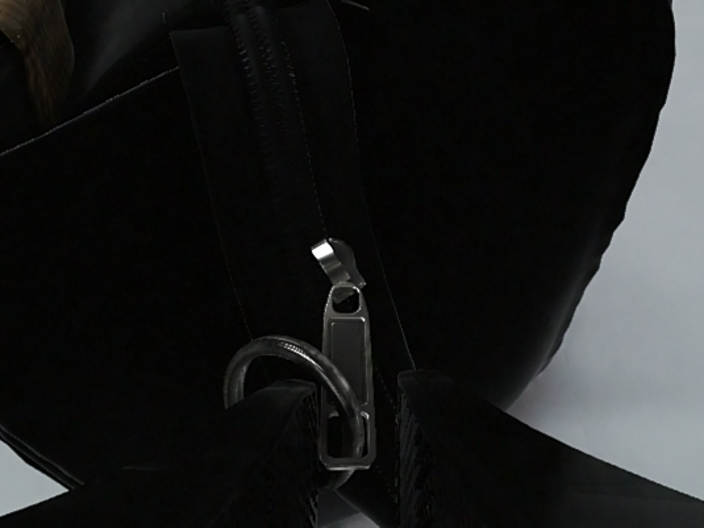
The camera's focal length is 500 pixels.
The Euclidean distance from the gripper fingertips to the point at (565, 316) is 101mm.
Reaching the point at (498, 186) means the fingers travel 29mm to the right, 37mm up and 35mm forward.
To land the fingertips on the point at (392, 236), translate the gripper 7mm to the right, 26mm up and 46mm forward.
